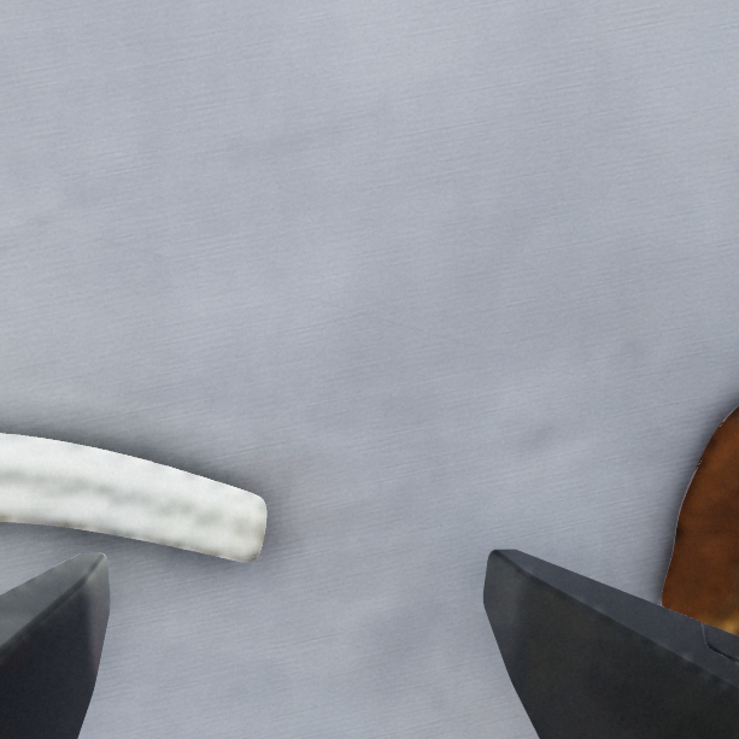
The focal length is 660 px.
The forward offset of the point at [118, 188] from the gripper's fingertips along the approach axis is 59 mm.
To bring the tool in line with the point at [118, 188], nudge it left.
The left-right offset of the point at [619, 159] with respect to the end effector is 76 mm to the right.
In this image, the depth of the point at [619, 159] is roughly 148 mm.
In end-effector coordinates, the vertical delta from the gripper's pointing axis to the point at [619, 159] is 71 mm up.
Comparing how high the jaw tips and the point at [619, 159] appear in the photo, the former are lower.
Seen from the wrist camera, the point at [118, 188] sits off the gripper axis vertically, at 64 mm up.
